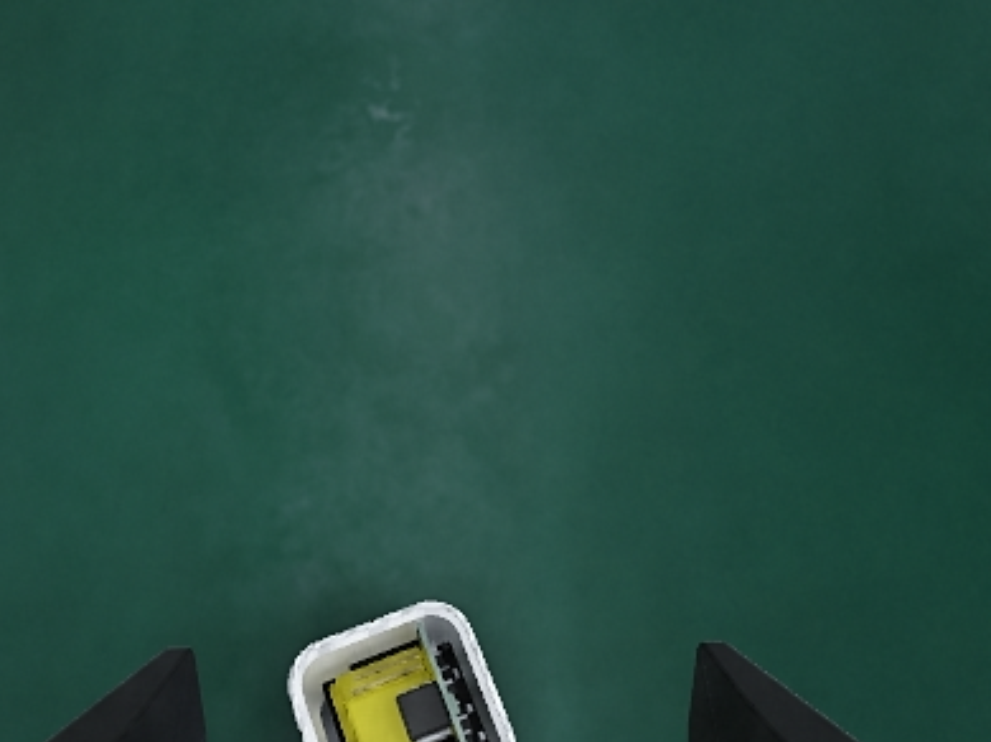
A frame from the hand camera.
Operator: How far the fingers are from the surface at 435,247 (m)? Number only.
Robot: 0.179
